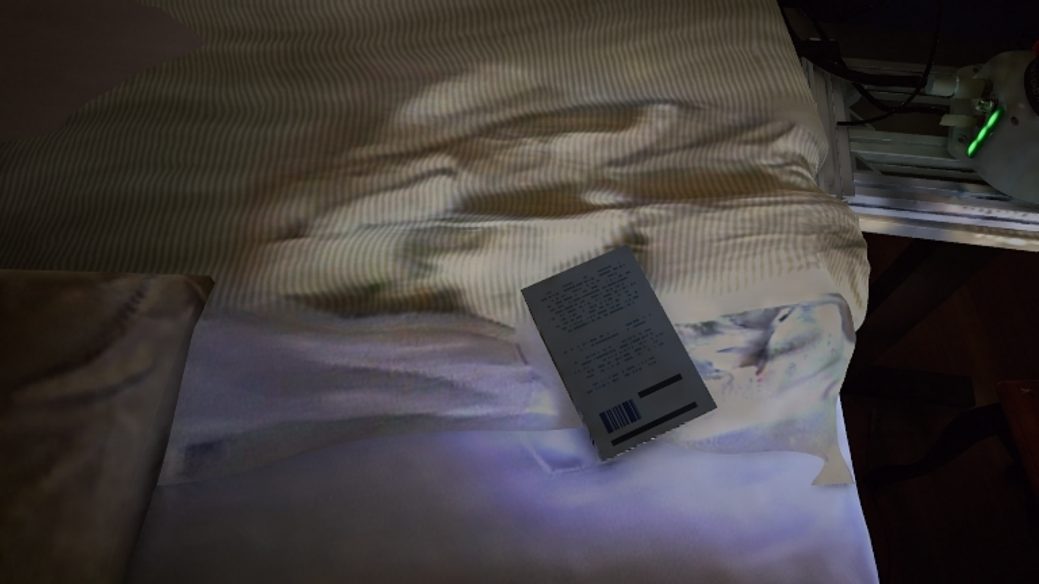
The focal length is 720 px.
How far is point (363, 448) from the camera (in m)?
0.727
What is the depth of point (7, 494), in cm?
58.0
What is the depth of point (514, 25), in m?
0.932
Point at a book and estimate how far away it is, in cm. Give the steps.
Location: (637, 387)
Opposite edges: (577, 265), (659, 435)
Span in the image = sqrt((659 - 577)^2 + (435 - 265)^2) = 189 px
Real span ≈ 19.5 cm
Distance from the camera = focal length * real span / span in the image = 720 * 19.5 / 189 = 74.3 cm
